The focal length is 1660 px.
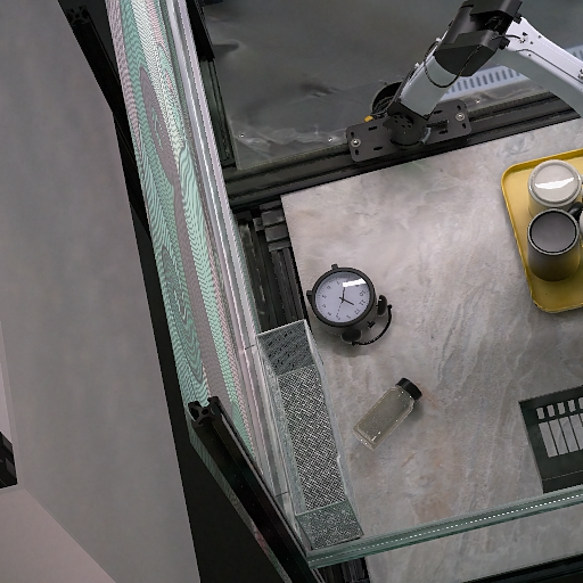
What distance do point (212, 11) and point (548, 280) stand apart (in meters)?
0.78

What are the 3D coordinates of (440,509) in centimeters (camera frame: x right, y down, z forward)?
(22.2, 32.6, 248.4)

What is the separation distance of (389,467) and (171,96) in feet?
2.19

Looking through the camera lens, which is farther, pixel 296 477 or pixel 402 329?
pixel 402 329

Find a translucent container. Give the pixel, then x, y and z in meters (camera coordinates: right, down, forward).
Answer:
[387, 404], at (0.146, 0.171, 2.516)

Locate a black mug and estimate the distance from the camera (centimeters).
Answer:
(547, 257), 252.7 centimeters

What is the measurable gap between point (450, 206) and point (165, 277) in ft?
3.46

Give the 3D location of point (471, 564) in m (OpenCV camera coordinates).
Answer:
(0.265, 0.400, 2.442)

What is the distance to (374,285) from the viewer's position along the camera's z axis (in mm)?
2651

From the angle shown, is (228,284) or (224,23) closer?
(228,284)

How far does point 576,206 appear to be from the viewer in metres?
2.56

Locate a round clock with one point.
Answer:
(343, 303)

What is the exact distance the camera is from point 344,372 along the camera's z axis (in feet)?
8.52

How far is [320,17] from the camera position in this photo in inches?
113.10

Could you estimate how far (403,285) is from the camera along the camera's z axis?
2643mm

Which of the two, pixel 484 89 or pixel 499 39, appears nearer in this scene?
pixel 499 39

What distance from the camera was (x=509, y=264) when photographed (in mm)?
2630

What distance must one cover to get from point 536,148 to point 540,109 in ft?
0.24

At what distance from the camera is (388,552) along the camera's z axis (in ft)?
8.10

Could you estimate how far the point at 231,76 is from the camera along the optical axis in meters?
2.85
